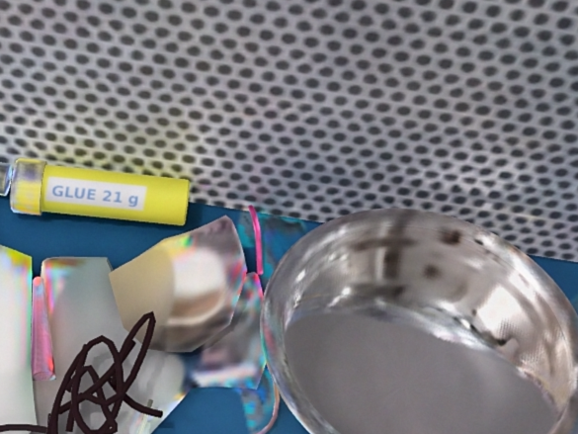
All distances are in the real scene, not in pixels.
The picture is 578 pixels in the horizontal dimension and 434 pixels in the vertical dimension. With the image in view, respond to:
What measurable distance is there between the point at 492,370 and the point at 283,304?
0.132m

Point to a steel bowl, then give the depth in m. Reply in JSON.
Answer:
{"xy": [404, 376], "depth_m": 0.587}

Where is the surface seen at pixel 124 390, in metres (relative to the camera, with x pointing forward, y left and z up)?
(0.521, 0.079, -0.084)

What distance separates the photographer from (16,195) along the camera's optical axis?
585 mm

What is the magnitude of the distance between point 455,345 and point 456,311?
1.9 cm

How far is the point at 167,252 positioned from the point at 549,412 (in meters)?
0.212

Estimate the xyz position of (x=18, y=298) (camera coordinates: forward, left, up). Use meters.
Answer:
(0.548, 0.138, -0.041)

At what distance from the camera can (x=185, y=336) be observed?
56.0cm

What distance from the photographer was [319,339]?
0.586m

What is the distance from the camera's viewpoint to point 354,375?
58.2 cm

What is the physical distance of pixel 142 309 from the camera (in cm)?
55.8

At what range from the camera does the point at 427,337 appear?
23.79 inches

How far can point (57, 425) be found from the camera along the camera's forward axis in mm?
511

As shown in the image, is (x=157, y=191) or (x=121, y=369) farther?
(x=157, y=191)

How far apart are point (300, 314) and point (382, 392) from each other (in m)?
0.062

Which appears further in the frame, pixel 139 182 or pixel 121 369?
pixel 139 182

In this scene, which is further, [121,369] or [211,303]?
[211,303]

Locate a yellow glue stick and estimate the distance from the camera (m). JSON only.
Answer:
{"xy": [97, 189], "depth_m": 0.592}

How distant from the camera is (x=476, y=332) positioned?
60.2 cm
